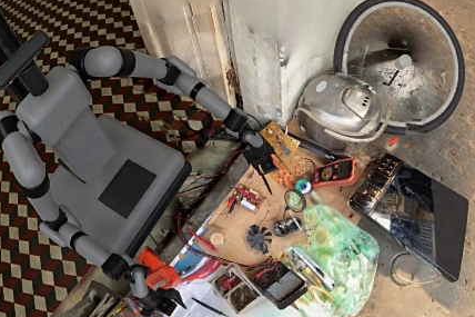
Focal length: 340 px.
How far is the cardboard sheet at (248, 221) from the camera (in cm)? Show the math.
Real size ≈ 28.6 cm
Endpoints: (222, 200), (284, 250)
Size in pixels = √((284 - 222)² + (250 - 200)²) = 80 px
Depth = focal length · real size / size in pixels = 340 · 28.6 / 80 = 121.5 cm
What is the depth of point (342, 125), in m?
1.165
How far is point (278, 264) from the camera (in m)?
1.046
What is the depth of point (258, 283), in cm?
100.0
